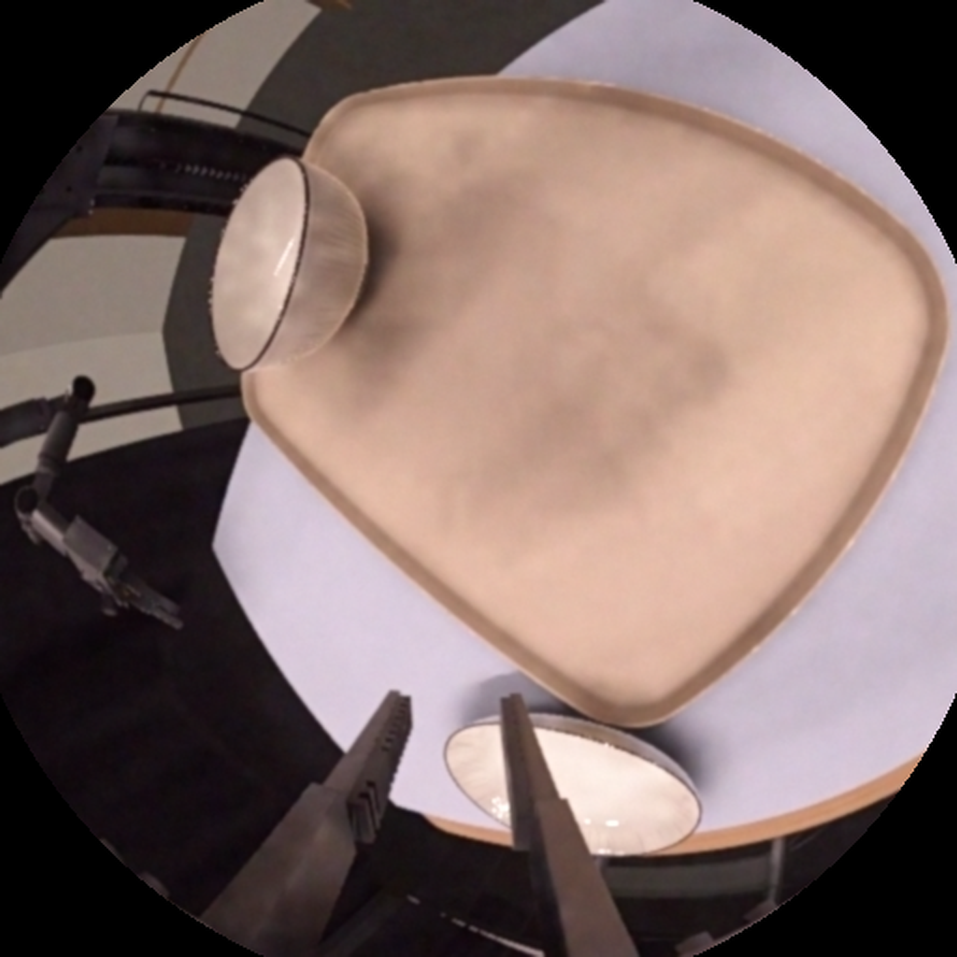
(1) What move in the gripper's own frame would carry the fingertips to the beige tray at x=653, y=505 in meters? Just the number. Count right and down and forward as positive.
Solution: 0.076, -0.066, 0.025
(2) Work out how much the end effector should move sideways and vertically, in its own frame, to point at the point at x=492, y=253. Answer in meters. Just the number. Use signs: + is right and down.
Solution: 0.014, -0.176
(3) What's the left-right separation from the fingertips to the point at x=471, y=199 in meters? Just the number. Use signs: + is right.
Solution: 0.004
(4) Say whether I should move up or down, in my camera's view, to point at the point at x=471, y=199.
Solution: up
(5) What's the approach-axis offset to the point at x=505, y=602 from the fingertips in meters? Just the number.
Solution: 0.080
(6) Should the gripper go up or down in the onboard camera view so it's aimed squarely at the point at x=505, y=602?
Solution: up
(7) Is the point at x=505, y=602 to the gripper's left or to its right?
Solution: right
